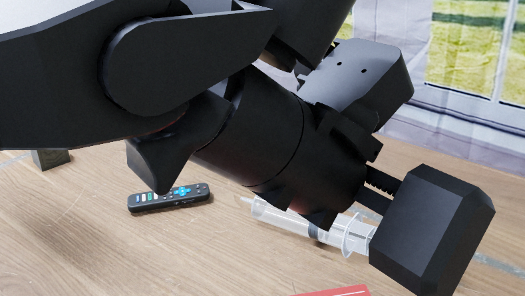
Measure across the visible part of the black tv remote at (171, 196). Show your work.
True size ≈ 13.4 cm
Opposite edges: (127, 204), (209, 191)
Apparent size = √((209 − 127)² + (204 − 191)²) = 83 px
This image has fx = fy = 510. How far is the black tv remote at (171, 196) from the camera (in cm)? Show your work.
Depth = focal length × true size / apparent size = 510 × 13.4 / 83 = 82.3 cm
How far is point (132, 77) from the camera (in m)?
0.178
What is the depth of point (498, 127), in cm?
87.7
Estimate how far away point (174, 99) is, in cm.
19.1
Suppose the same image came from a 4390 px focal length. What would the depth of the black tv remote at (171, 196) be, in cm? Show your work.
Depth = focal length × true size / apparent size = 4390 × 13.4 / 83 = 708.7 cm
